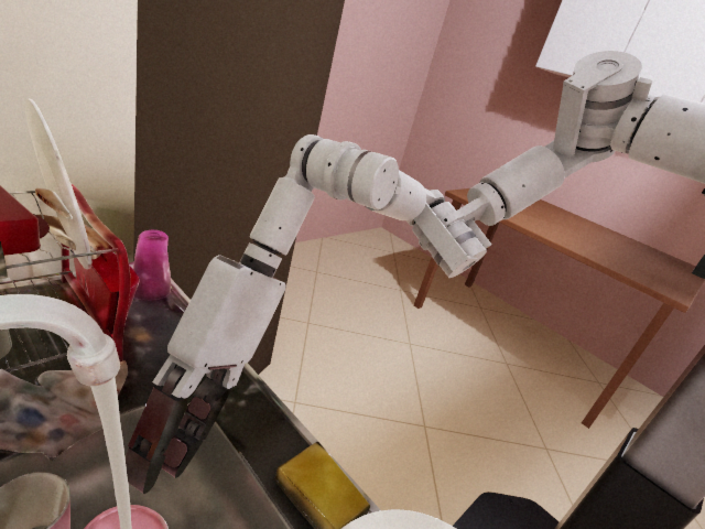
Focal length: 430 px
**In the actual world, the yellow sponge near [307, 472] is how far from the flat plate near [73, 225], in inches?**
Around 17.9 in

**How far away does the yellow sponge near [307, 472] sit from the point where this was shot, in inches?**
Around 22.7 in

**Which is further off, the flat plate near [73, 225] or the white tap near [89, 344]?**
The flat plate

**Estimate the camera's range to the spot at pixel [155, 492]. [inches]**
Around 24.9 in

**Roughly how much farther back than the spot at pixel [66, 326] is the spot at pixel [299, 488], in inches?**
Around 12.8 in

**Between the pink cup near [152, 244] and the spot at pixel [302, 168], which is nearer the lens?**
The spot at pixel [302, 168]

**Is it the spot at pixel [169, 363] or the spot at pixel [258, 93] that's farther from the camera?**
The spot at pixel [258, 93]

